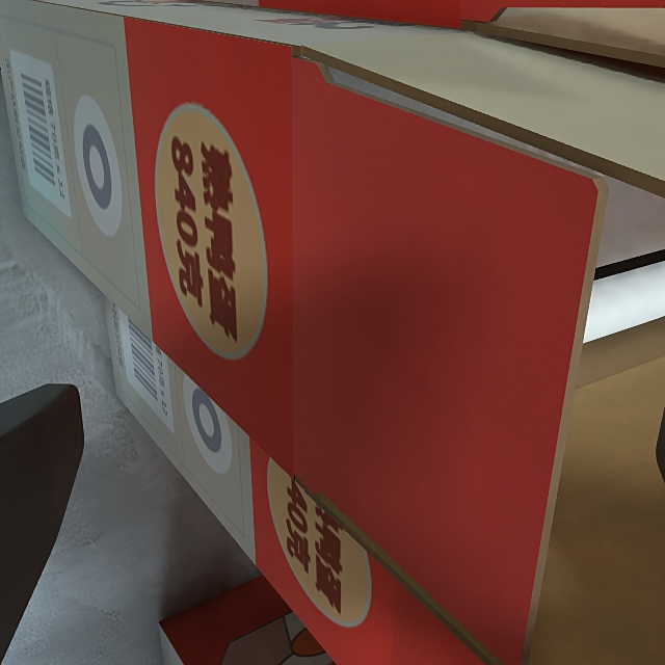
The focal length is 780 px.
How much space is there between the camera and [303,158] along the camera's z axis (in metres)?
0.130

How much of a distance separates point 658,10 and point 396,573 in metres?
0.113

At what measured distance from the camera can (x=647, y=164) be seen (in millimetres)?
81

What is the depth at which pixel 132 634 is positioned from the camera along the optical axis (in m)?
0.446

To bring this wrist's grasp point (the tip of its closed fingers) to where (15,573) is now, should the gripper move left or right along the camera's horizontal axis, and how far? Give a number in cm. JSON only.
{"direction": "left", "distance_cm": 4.2}

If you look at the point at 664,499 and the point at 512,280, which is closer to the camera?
the point at 512,280

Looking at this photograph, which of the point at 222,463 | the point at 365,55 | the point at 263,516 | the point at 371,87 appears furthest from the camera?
the point at 222,463

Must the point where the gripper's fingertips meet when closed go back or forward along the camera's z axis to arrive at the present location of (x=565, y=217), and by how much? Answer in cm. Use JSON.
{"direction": "back", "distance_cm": 2.7}

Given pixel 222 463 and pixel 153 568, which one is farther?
pixel 153 568

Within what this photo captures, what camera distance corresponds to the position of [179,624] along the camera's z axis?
1.477 ft

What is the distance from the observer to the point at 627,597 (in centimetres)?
13.1

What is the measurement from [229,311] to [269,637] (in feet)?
1.061

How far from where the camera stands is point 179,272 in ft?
0.626

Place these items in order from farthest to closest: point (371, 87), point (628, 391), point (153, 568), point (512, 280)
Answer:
point (153, 568)
point (628, 391)
point (371, 87)
point (512, 280)

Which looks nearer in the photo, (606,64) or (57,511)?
(57,511)

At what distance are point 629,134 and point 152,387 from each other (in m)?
0.267

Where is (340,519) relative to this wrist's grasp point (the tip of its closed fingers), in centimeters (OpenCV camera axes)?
(-0.4, 2.2, 3.8)

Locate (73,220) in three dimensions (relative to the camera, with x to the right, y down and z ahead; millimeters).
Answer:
(-87, -37, 263)

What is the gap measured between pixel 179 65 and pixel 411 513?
10.3 cm

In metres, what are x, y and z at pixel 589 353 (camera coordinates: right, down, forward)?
(0.072, 0.006, 0.219)

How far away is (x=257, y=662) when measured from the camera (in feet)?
1.398

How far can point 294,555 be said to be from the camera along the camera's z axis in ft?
0.803

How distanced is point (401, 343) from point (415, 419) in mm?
12

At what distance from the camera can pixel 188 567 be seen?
1.479ft

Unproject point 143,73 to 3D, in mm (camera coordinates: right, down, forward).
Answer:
(-44, -60, 181)

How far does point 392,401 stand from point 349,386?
0.013m

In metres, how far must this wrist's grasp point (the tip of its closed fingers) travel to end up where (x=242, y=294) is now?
0.061
